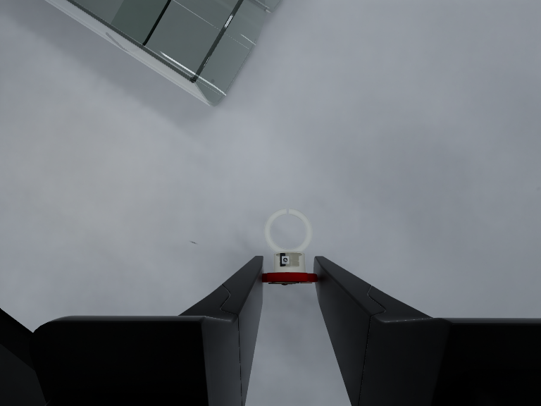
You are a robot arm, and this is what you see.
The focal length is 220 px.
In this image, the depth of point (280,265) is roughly 0.093 m.
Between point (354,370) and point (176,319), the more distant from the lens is point (354,370).
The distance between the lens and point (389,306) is 0.062 m.
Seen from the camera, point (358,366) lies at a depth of 0.064 m.
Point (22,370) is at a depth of 0.358 m.
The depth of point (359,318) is 0.063 m.
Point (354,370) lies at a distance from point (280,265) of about 0.041 m.
